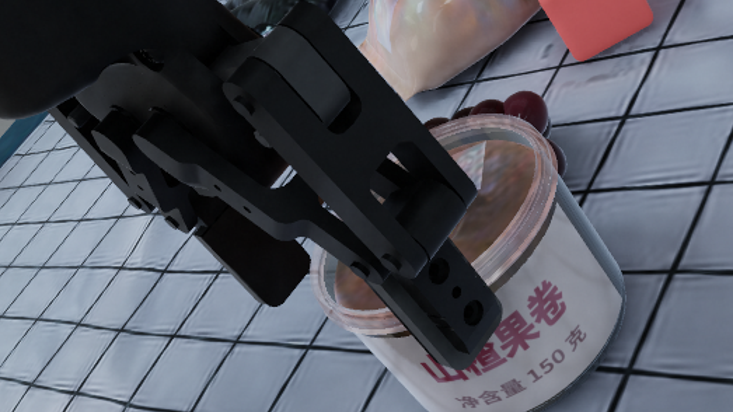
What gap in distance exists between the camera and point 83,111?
1.018 ft

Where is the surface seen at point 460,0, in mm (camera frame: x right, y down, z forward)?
(42, -92, 473)

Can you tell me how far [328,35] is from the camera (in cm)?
21.4

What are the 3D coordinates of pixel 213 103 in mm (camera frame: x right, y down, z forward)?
(-33, -23, 231)

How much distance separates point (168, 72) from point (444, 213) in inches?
2.66

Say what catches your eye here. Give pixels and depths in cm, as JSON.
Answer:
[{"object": "coral-red cube", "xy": [600, 18], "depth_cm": 43.0}]

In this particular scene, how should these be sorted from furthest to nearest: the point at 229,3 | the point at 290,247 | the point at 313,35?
the point at 229,3 > the point at 290,247 > the point at 313,35

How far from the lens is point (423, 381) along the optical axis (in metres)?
0.316

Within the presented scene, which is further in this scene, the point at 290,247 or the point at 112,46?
the point at 290,247

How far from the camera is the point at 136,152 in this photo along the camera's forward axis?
0.275 metres

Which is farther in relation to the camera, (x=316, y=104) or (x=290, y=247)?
(x=290, y=247)

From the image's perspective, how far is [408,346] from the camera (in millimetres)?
303

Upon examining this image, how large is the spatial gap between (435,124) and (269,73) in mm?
240

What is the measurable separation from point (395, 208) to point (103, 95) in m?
0.088

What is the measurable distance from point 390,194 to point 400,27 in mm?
253

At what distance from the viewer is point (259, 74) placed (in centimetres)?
20.7

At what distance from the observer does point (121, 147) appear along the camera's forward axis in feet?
0.886

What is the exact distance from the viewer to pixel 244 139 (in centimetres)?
24.2
